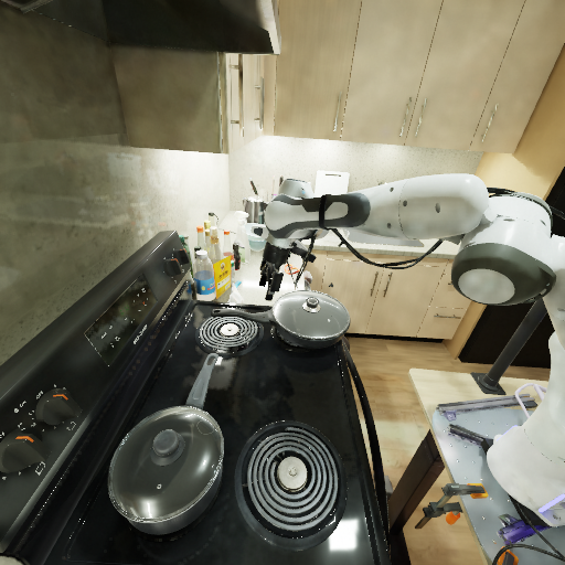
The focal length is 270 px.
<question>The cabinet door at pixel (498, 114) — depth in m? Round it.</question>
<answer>around 1.6 metres</answer>
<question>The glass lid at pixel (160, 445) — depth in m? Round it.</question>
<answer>around 0.5 metres</answer>
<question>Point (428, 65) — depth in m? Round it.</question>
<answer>around 1.5 metres</answer>
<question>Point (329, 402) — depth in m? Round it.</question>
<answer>around 0.7 metres</answer>
